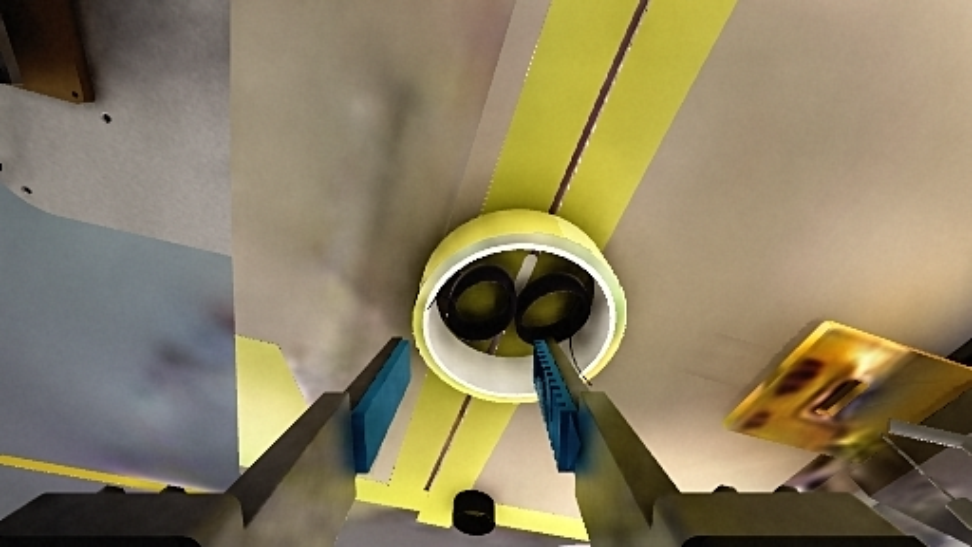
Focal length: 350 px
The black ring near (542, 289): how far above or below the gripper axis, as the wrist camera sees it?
0.02 metres up
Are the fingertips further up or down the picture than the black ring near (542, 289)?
down
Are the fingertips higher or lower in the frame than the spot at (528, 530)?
higher
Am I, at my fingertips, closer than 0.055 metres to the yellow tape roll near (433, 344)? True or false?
true
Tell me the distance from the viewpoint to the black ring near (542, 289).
0.15 metres
